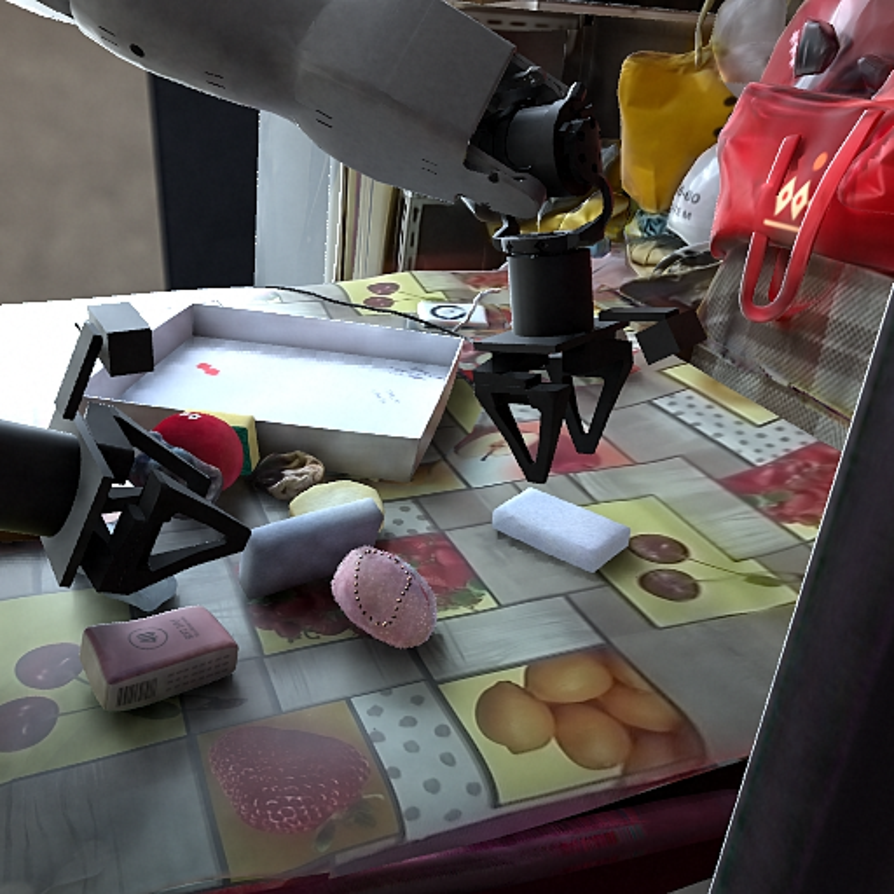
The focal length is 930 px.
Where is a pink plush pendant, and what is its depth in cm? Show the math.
Location: (395, 618)
Opposite edges: (339, 565), (432, 627)
Size in the image = √((432 − 339)² + (627 − 565)²) = 112 px
Physical size ≈ 6.7 cm
Distance from the camera = focal length × physical size / size in the image = 930 × 6.7 / 112 = 55.6 cm
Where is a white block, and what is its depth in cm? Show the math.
Location: (266, 556)
Opposite edges: (239, 568), (380, 525)
Size in the image = √((380 − 239)² + (568 − 525)²) = 147 px
Physical size ≈ 9.4 cm
Distance from the camera = focal length × physical size / size in the image = 930 × 9.4 / 147 = 59.5 cm
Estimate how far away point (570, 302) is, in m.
0.620
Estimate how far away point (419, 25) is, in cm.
58.4
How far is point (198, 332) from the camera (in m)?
1.004
